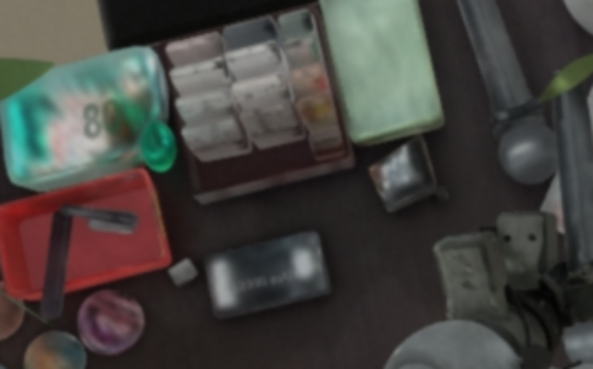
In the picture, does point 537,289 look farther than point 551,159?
No

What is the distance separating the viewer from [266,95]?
1537 mm

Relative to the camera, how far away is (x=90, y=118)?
5.159ft

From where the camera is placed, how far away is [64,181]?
1601mm

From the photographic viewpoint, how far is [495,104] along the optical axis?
60.39 inches

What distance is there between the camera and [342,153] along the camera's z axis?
5.106 ft

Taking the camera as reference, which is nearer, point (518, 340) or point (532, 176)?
point (518, 340)

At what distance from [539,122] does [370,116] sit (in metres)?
0.15

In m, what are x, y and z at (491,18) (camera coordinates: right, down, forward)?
(0.175, -0.150, 1.553)

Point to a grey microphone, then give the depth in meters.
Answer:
(585, 195), 1.427 meters

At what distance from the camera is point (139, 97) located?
157.2 cm

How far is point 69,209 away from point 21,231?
5.8 centimetres

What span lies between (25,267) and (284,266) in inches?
9.54

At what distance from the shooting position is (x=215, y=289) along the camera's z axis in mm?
1563

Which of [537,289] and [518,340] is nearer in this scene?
[518,340]

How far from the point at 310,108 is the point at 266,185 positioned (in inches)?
3.74

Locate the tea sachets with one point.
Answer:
[282, 116]

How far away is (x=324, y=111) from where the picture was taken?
1.53 m

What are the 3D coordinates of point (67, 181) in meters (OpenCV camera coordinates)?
(-0.208, -0.002, 1.603)
